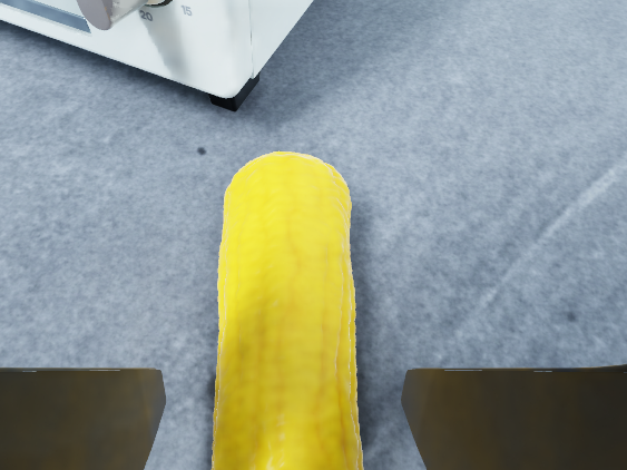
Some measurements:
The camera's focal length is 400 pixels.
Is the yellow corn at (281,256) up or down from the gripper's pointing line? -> Up
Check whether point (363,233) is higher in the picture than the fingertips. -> Yes
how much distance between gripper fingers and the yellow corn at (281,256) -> Around 3.4cm
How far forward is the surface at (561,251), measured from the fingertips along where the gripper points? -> Around 5.7cm
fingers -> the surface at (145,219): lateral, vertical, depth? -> 5.4cm left, 2.0cm up, 6.9cm forward
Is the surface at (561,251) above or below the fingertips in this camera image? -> Above
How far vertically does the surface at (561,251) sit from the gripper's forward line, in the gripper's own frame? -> 1.2cm up
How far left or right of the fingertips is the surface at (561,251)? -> 10.6cm right
